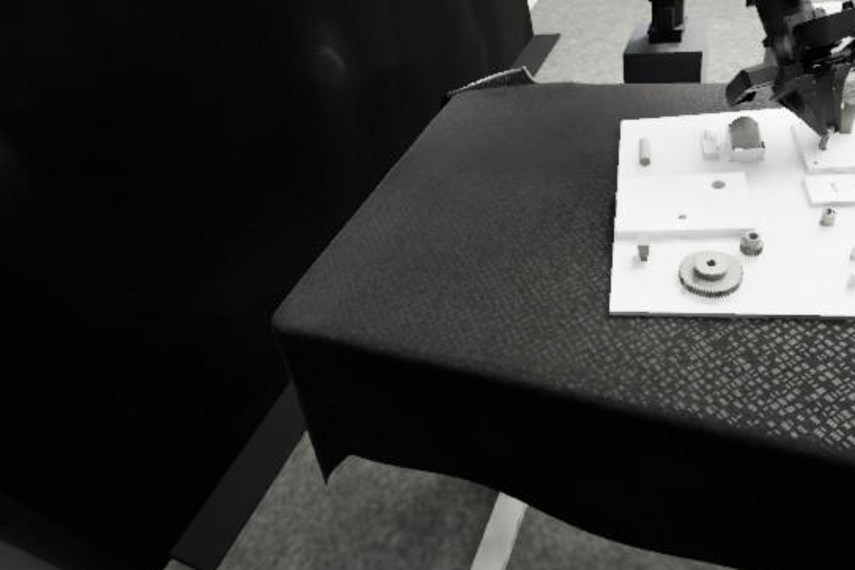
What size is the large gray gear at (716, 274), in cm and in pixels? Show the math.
Real size ≈ 6.2 cm
Opposite edges: (679, 274), (742, 274)
Size in the image = 742 − 679 = 63 px
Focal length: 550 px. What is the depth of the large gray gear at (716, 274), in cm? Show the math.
Depth = focal length × real size ÷ size in the image = 550 × 6.2 ÷ 63 = 54.1 cm
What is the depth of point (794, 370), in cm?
49.5
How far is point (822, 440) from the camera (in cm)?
44.5
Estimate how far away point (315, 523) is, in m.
1.32
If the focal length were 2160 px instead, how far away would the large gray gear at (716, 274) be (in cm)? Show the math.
Depth = focal length × real size ÷ size in the image = 2160 × 6.2 ÷ 63 = 212.6 cm
